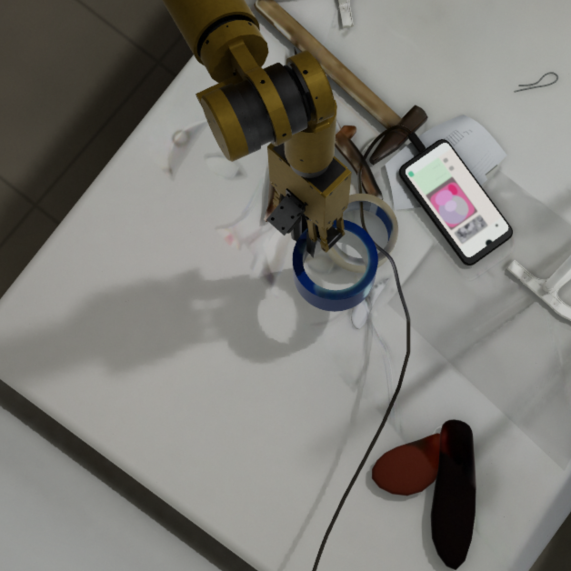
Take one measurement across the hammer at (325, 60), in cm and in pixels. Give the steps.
True size ~ 27.7 cm
Edges: (255, 9), (418, 128)
Size in pixels = sqrt((418 - 255)**2 + (128 - 9)**2) = 202 px
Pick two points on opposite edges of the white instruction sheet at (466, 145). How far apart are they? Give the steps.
True size ~ 9.9 cm
Edges: (437, 125), (498, 166)
Size in pixels = sqrt((498 - 437)**2 + (166 - 125)**2) = 73 px
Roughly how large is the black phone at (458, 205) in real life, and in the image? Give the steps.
True size ~ 16.4 cm
Edges: (419, 152), (491, 251)
Size in pixels = sqrt((491 - 419)**2 + (251 - 152)**2) = 122 px
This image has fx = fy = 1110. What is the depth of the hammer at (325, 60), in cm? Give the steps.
Distance = focal length * true size / size in pixels = 1110 * 27.7 / 202 = 152.2 cm
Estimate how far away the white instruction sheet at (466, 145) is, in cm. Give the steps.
Distance = focal length * true size / size in pixels = 1110 * 9.9 / 73 = 150.5 cm
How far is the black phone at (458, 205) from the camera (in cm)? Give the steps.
Distance = focal length * true size / size in pixels = 1110 * 16.4 / 122 = 149.2 cm
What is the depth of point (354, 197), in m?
1.44
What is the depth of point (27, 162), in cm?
223.8
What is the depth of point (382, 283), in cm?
146.8
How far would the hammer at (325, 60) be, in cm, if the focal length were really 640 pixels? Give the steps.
Distance = focal length * true size / size in pixels = 640 * 27.7 / 202 = 87.8 cm
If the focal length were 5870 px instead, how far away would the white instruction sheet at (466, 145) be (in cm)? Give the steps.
Distance = focal length * true size / size in pixels = 5870 * 9.9 / 73 = 796.1 cm
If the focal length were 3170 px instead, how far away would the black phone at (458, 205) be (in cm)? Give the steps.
Distance = focal length * true size / size in pixels = 3170 * 16.4 / 122 = 426.1 cm
